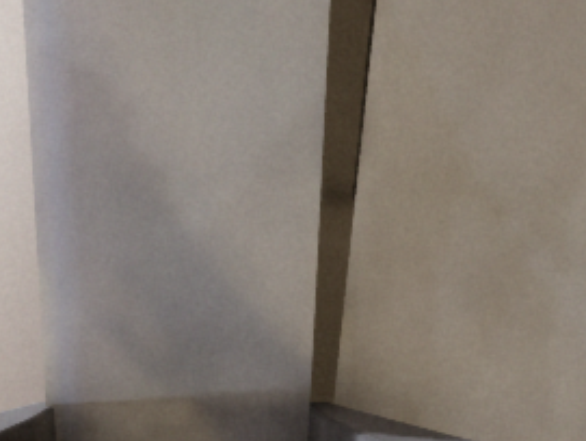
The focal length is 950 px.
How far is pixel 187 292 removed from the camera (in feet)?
0.274

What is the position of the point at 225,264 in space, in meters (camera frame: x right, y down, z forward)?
(-0.006, 0.004, 0.083)

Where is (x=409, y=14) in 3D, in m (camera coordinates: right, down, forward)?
(0.010, -0.018, 0.084)

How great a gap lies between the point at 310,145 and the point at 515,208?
0.076ft

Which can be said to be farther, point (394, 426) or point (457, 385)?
point (457, 385)

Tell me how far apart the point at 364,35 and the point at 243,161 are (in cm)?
21.1

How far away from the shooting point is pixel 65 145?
7.9 centimetres

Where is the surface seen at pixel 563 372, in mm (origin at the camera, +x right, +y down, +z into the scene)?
(27, 16, 99)

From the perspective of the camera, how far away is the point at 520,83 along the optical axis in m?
0.089

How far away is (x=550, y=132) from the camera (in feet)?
0.299

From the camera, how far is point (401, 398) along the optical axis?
3.75 inches

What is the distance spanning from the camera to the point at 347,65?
28.6 cm

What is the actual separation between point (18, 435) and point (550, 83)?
0.056 meters

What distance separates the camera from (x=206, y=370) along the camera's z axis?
8.6cm

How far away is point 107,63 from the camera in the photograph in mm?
77

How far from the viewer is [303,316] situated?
8.6 centimetres

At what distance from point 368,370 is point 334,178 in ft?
0.668
